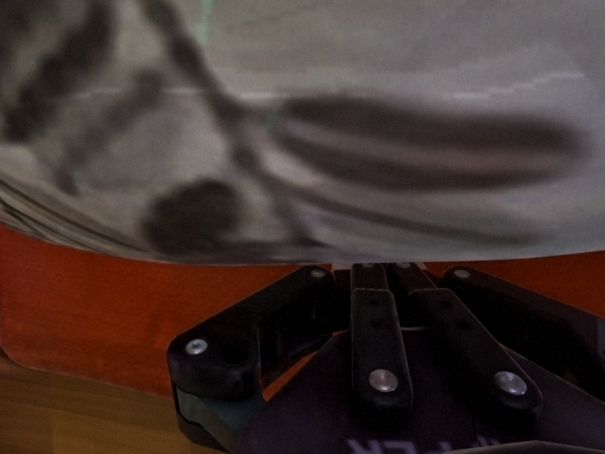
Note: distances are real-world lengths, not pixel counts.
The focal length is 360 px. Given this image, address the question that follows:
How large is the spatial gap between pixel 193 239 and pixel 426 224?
5.2cm

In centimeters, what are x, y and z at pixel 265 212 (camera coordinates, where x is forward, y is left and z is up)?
(7.0, 0.7, 0.3)

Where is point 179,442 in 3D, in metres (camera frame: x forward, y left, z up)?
(0.789, 0.270, -0.473)

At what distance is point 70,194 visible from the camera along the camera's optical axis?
0.255 ft

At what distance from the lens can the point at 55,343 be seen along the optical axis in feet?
0.770

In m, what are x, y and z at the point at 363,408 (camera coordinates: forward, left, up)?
(0.069, -0.012, -0.035)

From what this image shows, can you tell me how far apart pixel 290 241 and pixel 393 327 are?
34 millimetres

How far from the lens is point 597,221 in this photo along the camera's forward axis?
63 mm

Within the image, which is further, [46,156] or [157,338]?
[157,338]

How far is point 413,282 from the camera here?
0.115m

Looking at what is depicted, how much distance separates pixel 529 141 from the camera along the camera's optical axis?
5.0 cm

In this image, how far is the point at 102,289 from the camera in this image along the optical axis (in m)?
0.219

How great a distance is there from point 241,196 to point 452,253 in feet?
0.156

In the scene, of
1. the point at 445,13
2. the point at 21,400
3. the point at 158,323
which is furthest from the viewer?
the point at 21,400

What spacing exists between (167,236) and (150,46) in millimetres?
47

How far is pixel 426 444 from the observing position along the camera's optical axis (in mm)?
66

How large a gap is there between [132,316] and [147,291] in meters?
0.020

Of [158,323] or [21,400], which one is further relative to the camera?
[21,400]

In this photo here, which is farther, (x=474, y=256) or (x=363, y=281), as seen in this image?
(x=363, y=281)

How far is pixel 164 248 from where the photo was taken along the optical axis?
0.093 metres

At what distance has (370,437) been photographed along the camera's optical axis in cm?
6.7

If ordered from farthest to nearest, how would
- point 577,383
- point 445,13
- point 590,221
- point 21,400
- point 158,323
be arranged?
point 21,400, point 158,323, point 577,383, point 590,221, point 445,13

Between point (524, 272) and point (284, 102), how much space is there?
0.525 ft
